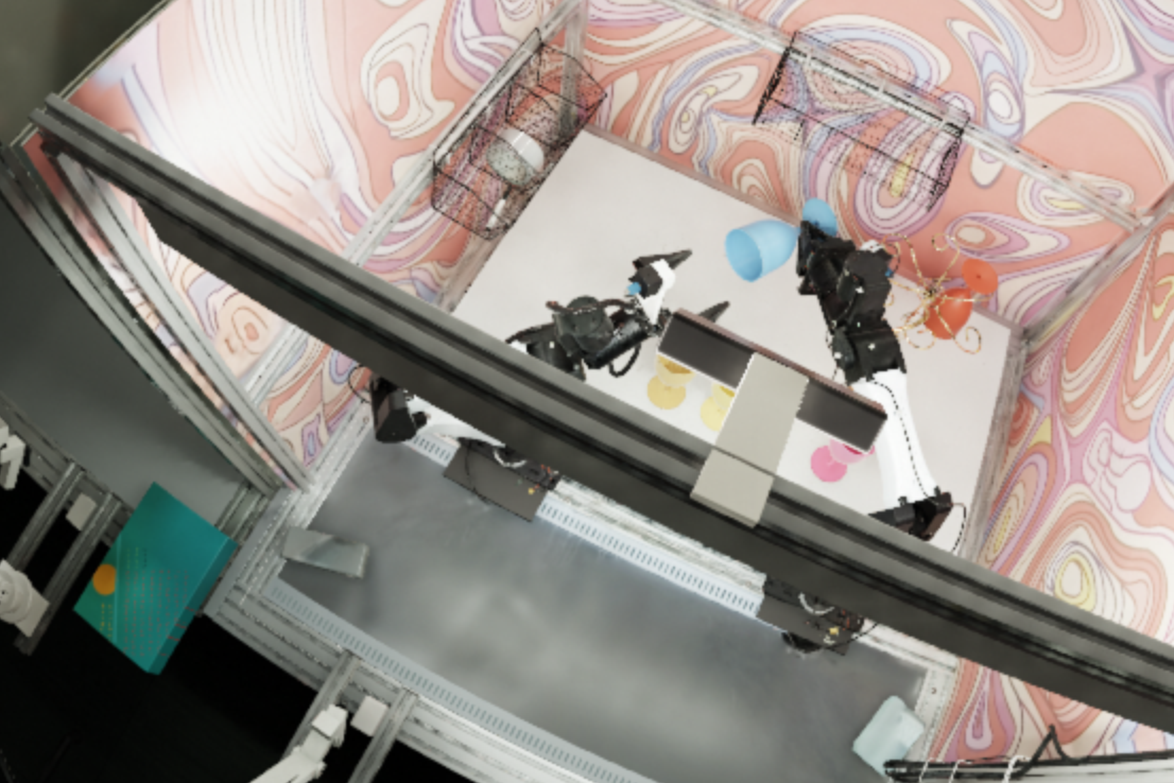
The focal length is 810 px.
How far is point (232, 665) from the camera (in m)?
1.746
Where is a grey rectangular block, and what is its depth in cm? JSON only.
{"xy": [321, 554], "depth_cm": 124.0}
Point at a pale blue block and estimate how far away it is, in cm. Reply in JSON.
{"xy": [877, 745], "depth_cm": 122.5}
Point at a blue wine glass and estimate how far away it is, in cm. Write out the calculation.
Position in the image: (750, 249)
Edge pixels: (729, 263), (795, 227)
Size in pixels = √((795 − 729)² + (263 − 227)²) = 75 px
Actual size ≈ 11.2 cm
Depth = focal length × actual size / size in pixels = 810 × 11.2 / 75 = 121.0 cm
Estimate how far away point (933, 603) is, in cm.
44.8
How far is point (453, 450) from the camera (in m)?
1.403
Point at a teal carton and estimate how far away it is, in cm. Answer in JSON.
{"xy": [141, 571], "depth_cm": 112.8}
